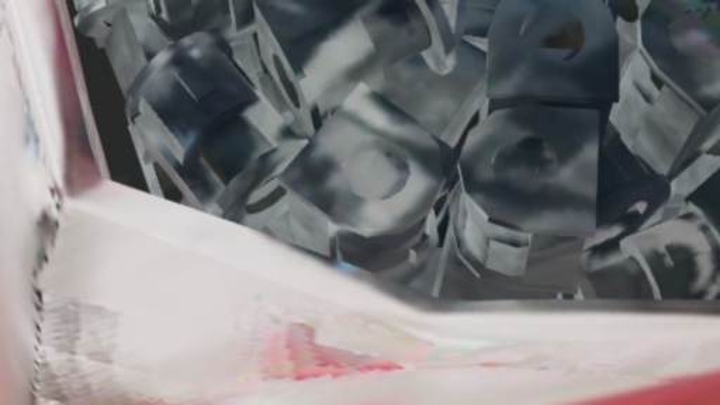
Input: Less than 0.75 m between the lens and the surface at (390, 251)? Return JSON.
Output: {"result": true}
Input: Estimate the camera's range to the surface at (142, 97). (Unit: metres) Return JSON.
Output: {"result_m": 0.383}
Input: please estimate depth for the grey metal component at pixel (542, 208)
(Unit: metres) Return JSON.
Output: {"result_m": 0.358}
